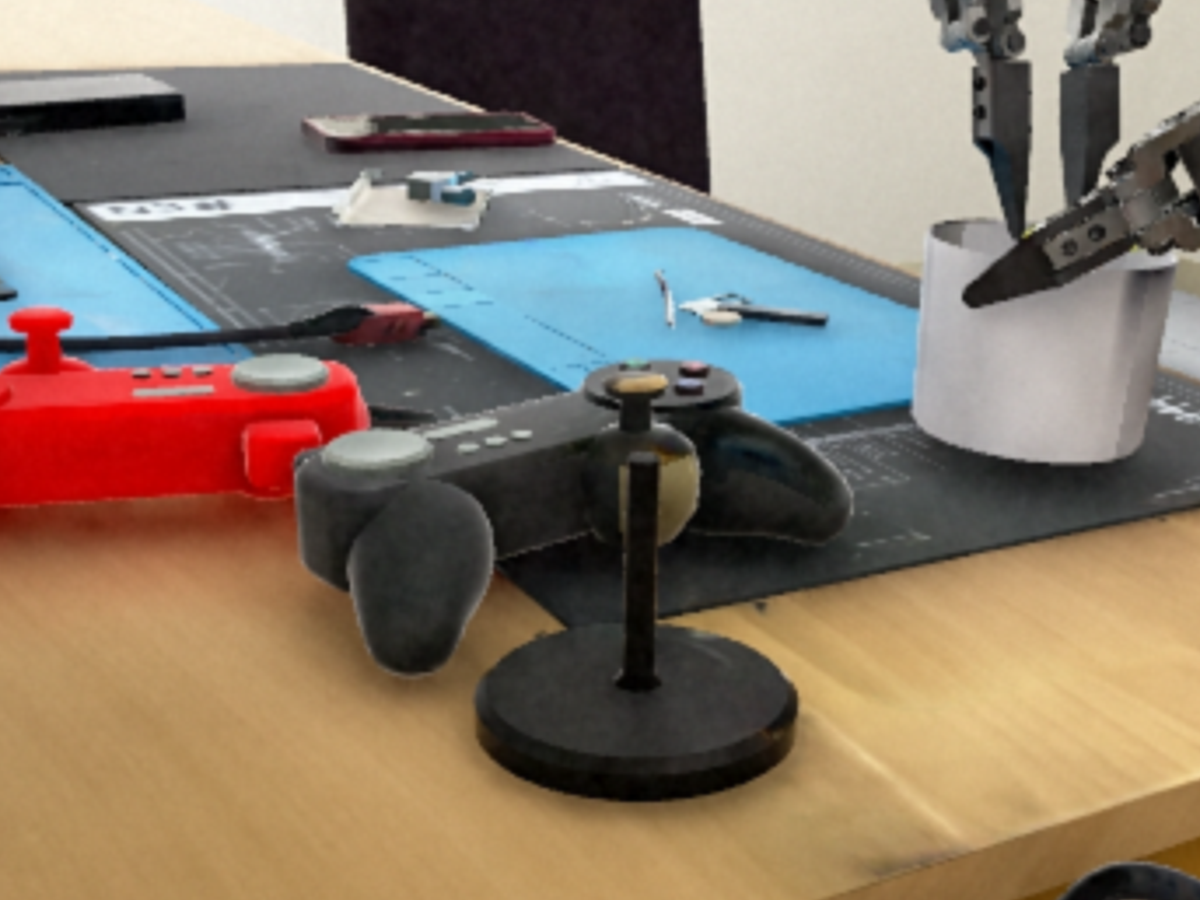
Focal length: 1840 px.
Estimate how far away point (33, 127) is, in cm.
113.8
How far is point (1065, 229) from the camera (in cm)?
58.3
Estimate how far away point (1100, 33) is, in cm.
62.7
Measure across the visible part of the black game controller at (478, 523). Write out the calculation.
Physical span: about 14.5 cm
Endpoints: (318, 577), (776, 425)
Apparent span = sqrt((776 - 318)^2 + (577 - 425)^2) = 483 px
